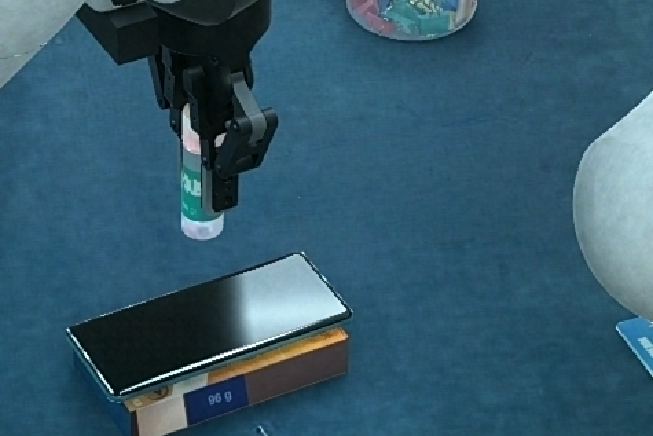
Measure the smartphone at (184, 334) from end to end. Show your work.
Real size ≈ 16.7 cm
Opposite edges: (86, 367), (329, 286)
Apparent size = √((329 - 86)² + (367 - 286)²) = 256 px
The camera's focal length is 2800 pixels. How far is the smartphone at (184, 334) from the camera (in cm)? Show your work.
Depth = focal length × real size / apparent size = 2800 × 16.7 / 256 = 182.7 cm
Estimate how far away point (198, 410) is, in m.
1.71
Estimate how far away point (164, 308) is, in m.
1.74
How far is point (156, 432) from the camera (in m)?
1.70
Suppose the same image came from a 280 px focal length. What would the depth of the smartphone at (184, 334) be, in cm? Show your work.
Depth = focal length × real size / apparent size = 280 × 16.7 / 256 = 18.3 cm
